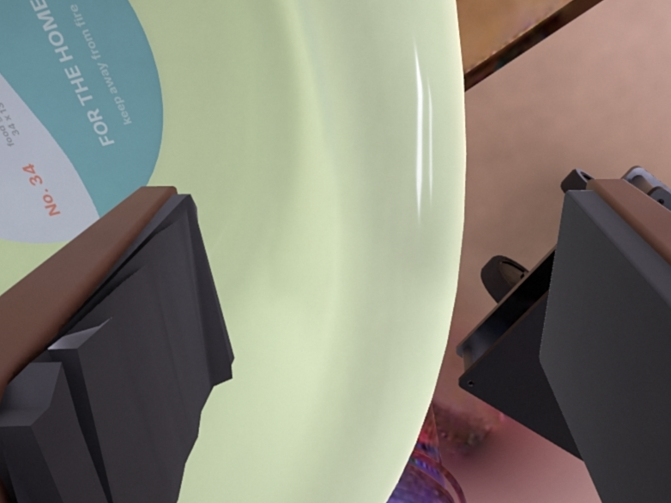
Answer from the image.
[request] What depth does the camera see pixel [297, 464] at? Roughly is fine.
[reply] Pixel [297, 464] sits about 0.11 m away.
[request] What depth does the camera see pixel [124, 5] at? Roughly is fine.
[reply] Pixel [124, 5] sits about 0.19 m away.
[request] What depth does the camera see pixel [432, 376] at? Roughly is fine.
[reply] Pixel [432, 376] sits about 0.09 m away.
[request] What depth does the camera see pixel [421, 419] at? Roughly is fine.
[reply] Pixel [421, 419] sits about 0.10 m away.
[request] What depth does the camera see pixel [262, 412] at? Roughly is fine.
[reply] Pixel [262, 412] sits about 0.15 m away.
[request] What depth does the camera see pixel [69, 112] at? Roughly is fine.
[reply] Pixel [69, 112] sits about 0.22 m away.
